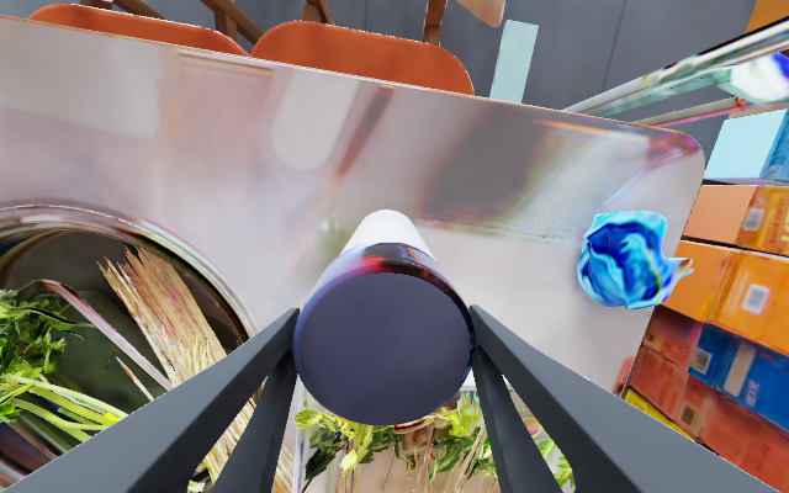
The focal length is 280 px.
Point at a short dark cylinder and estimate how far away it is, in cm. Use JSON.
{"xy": [414, 334], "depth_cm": 9.5}
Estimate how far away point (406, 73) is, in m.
0.523
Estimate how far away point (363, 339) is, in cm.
9.5
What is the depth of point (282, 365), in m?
0.095
